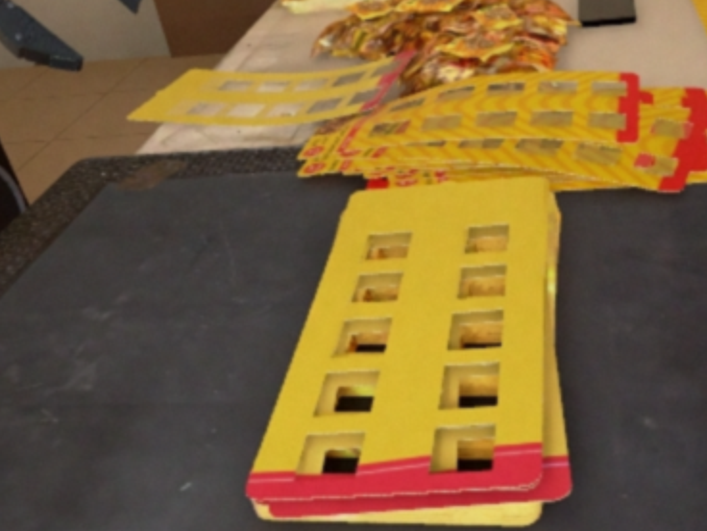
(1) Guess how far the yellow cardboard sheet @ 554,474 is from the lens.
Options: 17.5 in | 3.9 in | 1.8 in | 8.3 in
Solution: 17.5 in
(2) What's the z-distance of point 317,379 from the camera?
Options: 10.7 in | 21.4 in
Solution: 21.4 in
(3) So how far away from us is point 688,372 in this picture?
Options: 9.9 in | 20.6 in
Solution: 20.6 in
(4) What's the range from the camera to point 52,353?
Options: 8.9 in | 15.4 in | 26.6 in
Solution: 26.6 in
